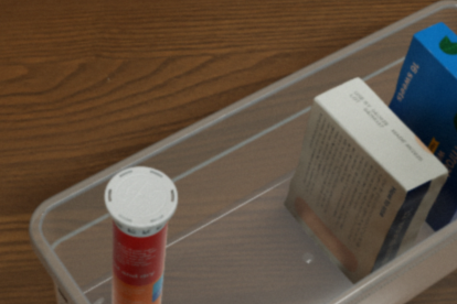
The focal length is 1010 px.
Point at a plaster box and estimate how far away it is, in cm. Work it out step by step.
Position in the image: (351, 161)
Endpoints: (306, 126), (414, 242)
Size in the image = sqrt((414 - 306)^2 + (242 - 126)^2) = 158 px
Real size: about 9.5 cm
Distance = focal length * real size / size in the image = 1010 * 9.5 / 158 = 60.7 cm
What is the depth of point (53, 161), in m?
0.654
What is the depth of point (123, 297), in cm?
53.8
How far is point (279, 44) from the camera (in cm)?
73.4
